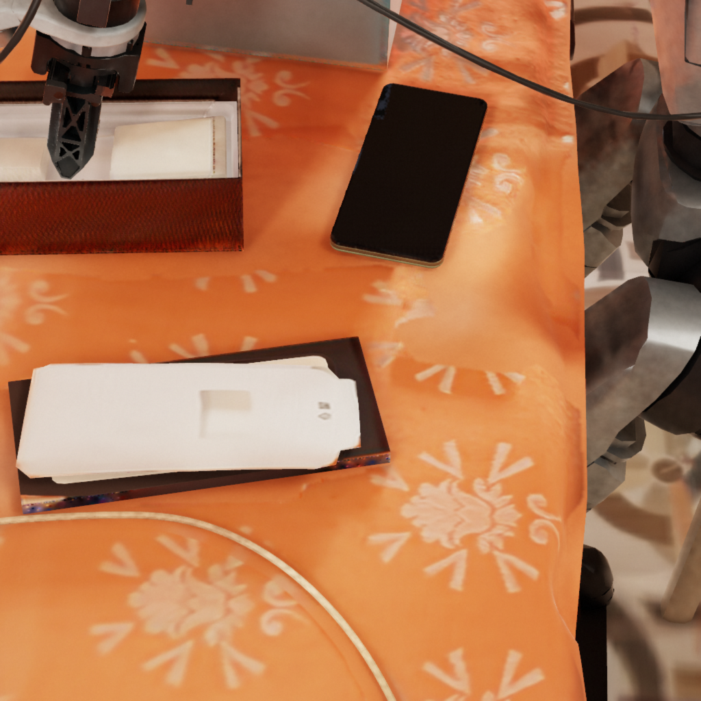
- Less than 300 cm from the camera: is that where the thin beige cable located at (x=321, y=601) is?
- yes
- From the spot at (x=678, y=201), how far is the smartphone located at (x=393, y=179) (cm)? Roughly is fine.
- around 20 cm
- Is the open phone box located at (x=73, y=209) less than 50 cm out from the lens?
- no
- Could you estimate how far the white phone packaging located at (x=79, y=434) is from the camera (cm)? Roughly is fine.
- around 107 cm
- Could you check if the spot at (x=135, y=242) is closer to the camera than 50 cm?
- no
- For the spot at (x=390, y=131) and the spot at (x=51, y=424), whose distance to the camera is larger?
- the spot at (x=390, y=131)
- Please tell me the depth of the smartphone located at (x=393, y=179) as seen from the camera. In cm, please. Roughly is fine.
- around 124 cm
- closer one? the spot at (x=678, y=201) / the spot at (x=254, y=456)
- the spot at (x=254, y=456)
